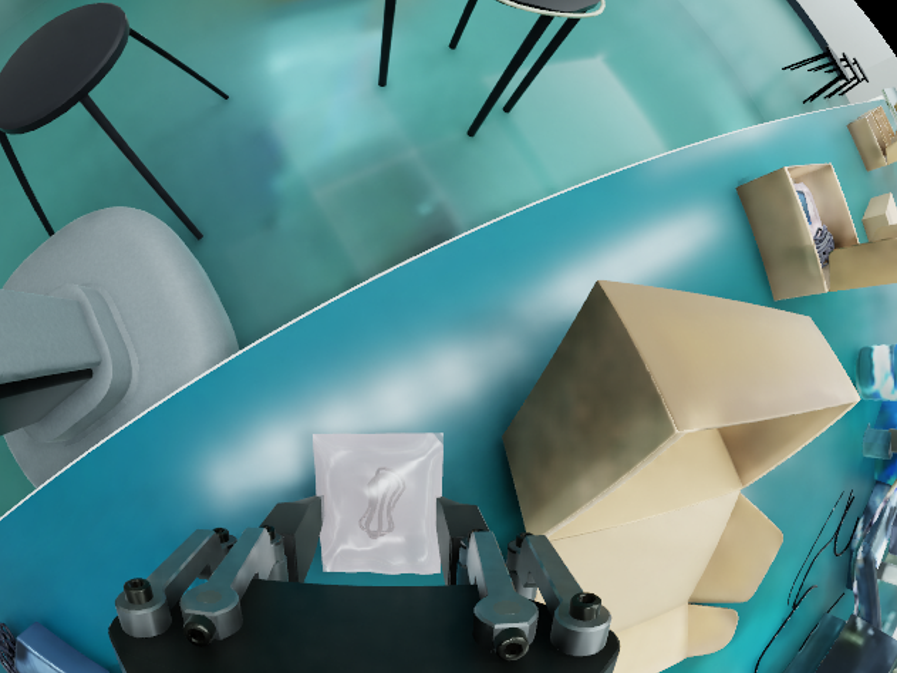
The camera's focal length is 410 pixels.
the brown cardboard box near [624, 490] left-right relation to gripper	Right.
